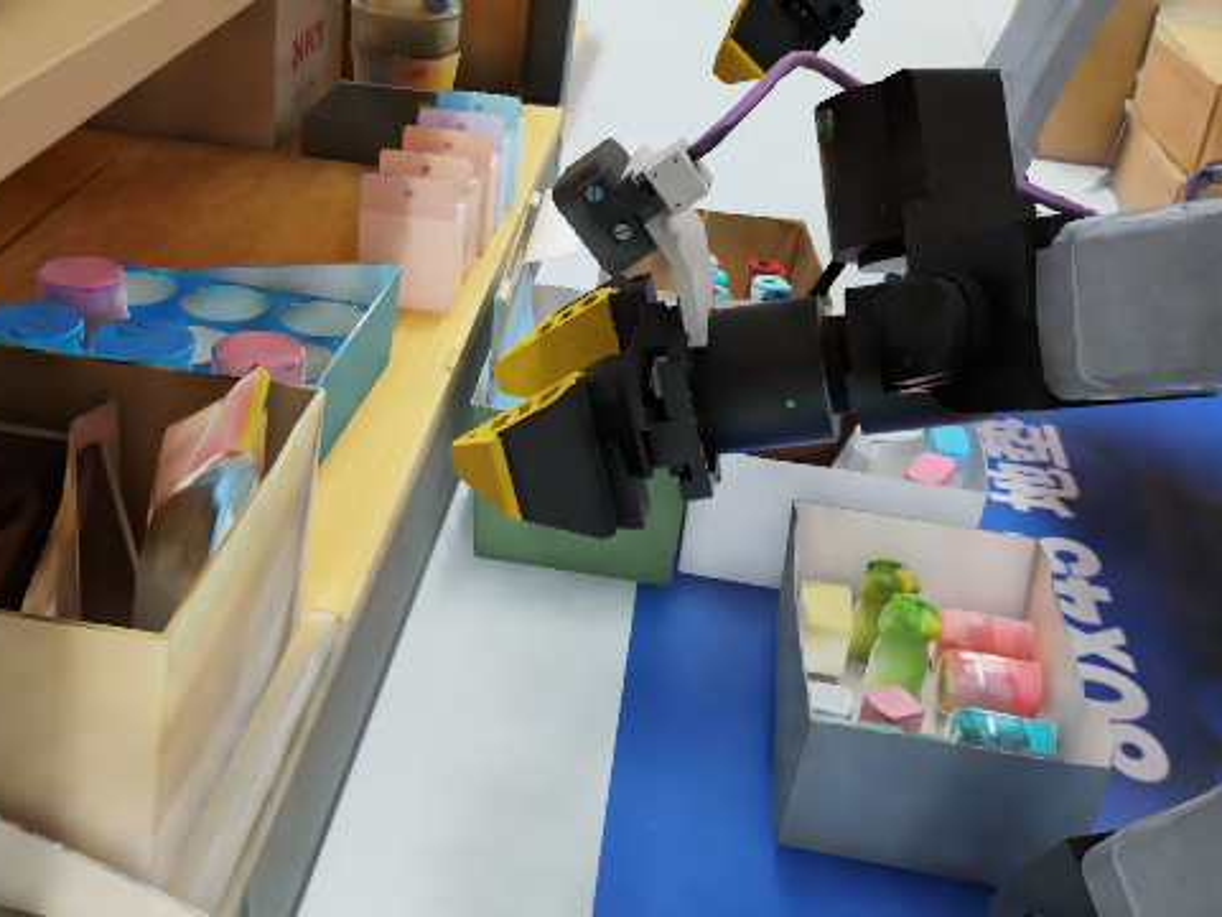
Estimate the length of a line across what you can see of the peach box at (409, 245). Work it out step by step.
Real size ≈ 7.7 cm
Endpoints: (404, 307), (416, 178)
Apparent size = √((416 - 404)² + (307 - 178)²) = 130 px
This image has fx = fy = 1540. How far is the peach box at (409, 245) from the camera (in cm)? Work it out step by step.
Distance from the camera = focal length · real size / apparent size = 1540 · 7.7 / 130 = 91.2 cm
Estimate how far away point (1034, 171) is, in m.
1.631
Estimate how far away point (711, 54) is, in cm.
200.4
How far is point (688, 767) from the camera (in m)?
0.741
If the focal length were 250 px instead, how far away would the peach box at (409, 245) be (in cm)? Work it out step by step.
Distance from the camera = focal length · real size / apparent size = 250 · 7.7 / 130 = 14.8 cm
